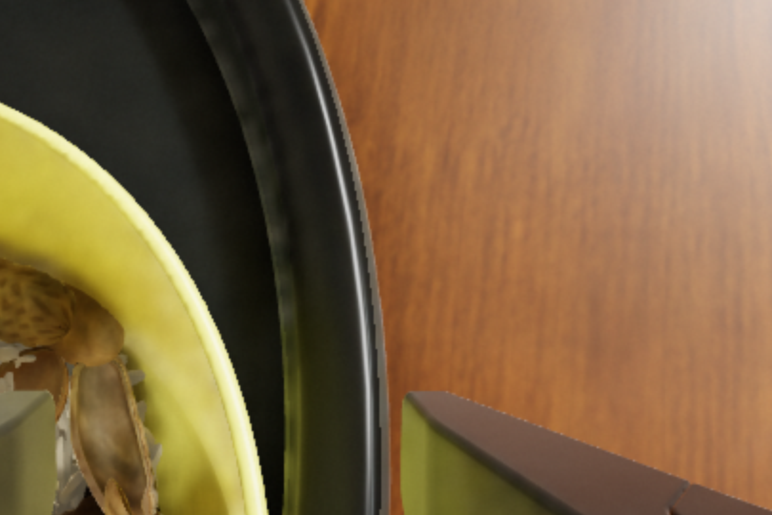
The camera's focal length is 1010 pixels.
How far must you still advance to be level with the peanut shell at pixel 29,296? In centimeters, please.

3.4 centimeters

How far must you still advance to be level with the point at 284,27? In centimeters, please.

4.9 centimeters

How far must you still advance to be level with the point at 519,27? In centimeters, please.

6.9 centimeters

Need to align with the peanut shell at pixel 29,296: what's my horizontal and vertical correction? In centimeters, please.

left 2.6 centimeters / up 0.6 centimeters

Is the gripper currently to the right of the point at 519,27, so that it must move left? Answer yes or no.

no

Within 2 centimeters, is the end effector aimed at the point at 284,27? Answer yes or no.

no

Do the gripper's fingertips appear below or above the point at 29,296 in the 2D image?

below

